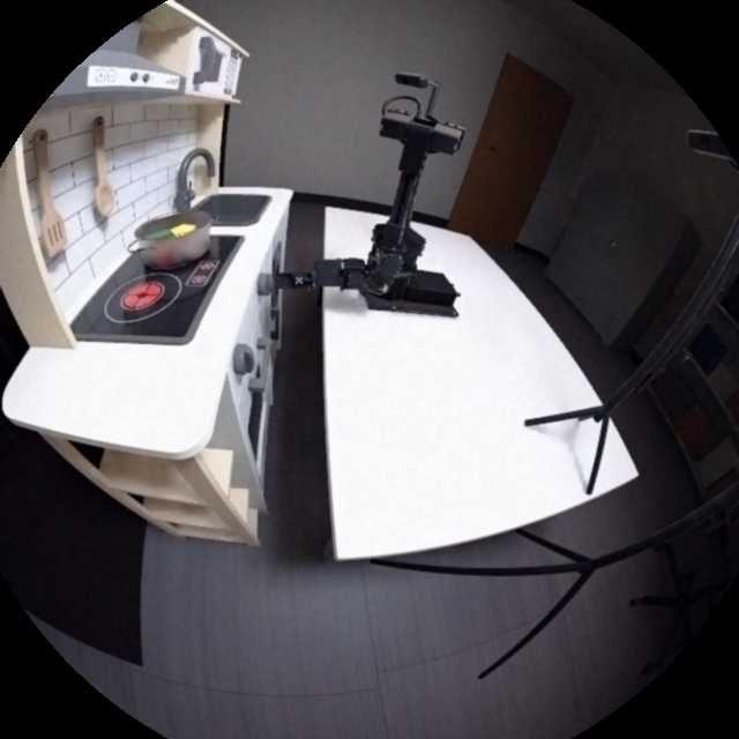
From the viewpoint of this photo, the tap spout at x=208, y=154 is 18.4 inches away.
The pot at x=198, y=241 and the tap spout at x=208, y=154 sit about 15.0 inches from each other.
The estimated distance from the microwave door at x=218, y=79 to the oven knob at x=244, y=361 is 23.7 inches.
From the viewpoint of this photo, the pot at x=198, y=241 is 12.8 inches away.
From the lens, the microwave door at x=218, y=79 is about 12.4 inches away.
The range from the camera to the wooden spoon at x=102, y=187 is 8.5 inches.
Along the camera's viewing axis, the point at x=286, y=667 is 14.8 inches out.
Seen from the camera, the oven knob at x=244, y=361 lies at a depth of 12.8 inches.
